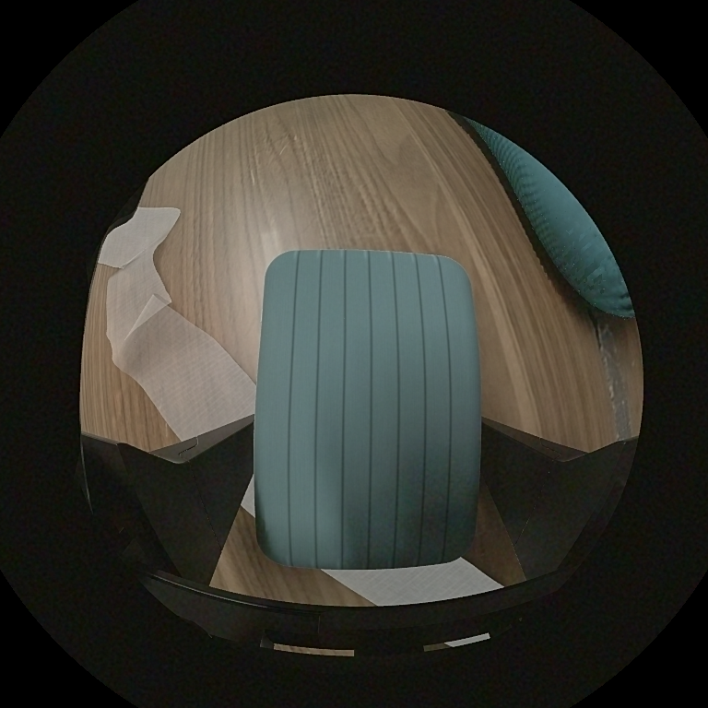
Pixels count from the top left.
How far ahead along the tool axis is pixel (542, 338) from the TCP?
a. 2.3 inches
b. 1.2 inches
b.
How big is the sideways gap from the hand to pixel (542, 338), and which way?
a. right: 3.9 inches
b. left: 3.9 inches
a.
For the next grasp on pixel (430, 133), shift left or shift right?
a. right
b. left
a.
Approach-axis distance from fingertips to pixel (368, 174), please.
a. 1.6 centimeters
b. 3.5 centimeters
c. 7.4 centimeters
c.
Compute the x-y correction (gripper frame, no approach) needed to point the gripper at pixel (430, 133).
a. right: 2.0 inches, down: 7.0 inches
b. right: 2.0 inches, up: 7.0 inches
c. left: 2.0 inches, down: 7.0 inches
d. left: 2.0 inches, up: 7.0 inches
b.
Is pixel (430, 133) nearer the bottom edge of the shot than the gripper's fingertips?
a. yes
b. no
b.
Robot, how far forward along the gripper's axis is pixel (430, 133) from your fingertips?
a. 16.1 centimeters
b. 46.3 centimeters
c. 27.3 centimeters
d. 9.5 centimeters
d.
